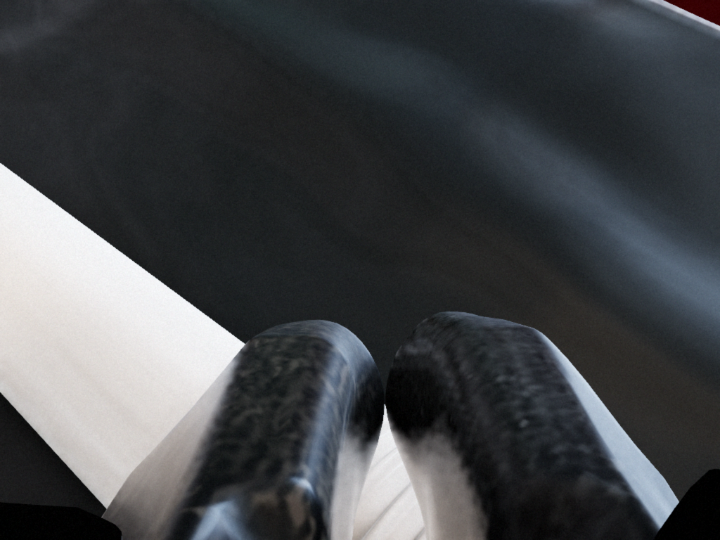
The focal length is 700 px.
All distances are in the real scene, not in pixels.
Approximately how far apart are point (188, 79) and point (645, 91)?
16.1 cm

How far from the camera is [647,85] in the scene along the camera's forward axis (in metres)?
0.249

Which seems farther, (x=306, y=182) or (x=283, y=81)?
(x=283, y=81)

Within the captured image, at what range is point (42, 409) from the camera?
5.10 inches

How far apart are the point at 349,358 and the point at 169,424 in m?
0.058

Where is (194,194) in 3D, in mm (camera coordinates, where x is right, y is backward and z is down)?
(-50, -214, -23)

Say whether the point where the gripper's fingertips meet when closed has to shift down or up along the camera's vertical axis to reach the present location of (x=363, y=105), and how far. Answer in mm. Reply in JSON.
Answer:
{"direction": "up", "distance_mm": 69}

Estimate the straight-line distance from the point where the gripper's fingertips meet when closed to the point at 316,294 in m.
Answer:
0.096

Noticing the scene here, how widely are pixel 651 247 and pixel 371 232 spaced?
0.080 meters

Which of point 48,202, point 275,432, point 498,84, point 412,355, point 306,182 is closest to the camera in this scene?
point 275,432

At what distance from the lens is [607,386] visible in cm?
17.2

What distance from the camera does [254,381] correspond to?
54 mm

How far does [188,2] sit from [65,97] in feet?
0.229

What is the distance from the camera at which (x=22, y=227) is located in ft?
0.488

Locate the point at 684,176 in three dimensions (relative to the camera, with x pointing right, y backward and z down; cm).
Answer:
(10.1, -22.0, -2.9)

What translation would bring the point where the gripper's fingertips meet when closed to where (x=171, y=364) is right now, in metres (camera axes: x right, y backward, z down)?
(-0.036, -0.029, 0.004)

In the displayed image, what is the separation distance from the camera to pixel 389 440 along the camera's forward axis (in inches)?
4.50

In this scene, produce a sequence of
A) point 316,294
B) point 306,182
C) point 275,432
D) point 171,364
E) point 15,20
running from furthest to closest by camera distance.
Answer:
point 15,20
point 306,182
point 316,294
point 171,364
point 275,432

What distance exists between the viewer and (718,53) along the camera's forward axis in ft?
0.860

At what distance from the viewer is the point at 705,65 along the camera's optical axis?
0.257m

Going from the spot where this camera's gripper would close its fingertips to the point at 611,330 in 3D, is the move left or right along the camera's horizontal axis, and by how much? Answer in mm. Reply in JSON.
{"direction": "right", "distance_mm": 62}

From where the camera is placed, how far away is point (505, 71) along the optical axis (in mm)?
254

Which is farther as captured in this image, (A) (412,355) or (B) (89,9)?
(B) (89,9)

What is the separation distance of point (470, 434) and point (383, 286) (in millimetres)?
142

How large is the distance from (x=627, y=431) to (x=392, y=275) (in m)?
0.071

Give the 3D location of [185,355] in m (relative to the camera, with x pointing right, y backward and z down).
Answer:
(-0.031, -0.126, 0.015)

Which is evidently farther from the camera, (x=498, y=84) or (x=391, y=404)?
(x=498, y=84)
